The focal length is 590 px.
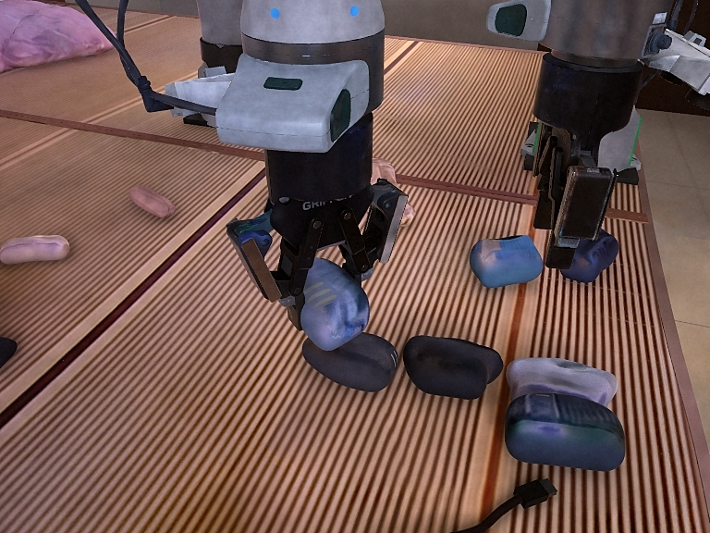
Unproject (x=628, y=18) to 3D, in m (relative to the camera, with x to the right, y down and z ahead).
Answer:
(0.185, -0.168, 0.402)

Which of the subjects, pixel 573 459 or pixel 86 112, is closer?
pixel 573 459

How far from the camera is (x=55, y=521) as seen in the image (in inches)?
16.53

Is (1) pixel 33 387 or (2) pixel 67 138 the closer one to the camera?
(1) pixel 33 387

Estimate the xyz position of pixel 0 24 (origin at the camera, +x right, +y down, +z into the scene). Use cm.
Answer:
(-77.1, -52.6, 129.0)

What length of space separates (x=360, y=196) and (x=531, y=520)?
0.266m

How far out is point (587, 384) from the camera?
0.496 m

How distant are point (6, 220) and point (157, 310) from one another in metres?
0.302

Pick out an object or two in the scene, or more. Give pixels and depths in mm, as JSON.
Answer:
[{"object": "black cable", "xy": [541, 492], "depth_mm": 440}, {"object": "black rolled socks", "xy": [443, 364], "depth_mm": 510}, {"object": "bright blue rolled socks", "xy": [507, 268], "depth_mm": 650}]

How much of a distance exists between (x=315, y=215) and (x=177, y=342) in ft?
0.800

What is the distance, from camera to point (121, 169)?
0.903 m

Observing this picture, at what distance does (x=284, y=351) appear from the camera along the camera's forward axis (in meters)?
0.574

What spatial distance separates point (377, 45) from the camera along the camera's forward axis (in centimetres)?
35.2

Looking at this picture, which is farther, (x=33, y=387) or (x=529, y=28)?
(x=33, y=387)

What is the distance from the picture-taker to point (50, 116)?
1084 millimetres

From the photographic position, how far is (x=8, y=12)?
4.334ft

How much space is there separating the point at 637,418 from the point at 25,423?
51.9 cm

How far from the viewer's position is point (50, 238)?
0.691 m
